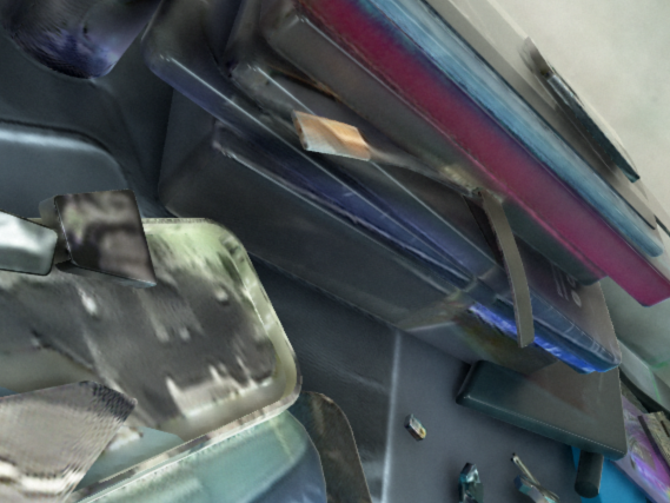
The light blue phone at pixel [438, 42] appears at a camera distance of 15.6 cm.
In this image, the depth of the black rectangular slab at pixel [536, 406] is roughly 23.8 cm.
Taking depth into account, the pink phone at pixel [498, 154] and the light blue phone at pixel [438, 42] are 3.9 cm apart.
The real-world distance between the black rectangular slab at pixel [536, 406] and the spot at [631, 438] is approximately 7.8 cm.
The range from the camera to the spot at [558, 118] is 19.3 cm.
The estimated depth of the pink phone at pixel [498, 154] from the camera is 18.1 cm.
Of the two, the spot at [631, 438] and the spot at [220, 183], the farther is the spot at [631, 438].
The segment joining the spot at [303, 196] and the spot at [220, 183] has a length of 2.1 cm.
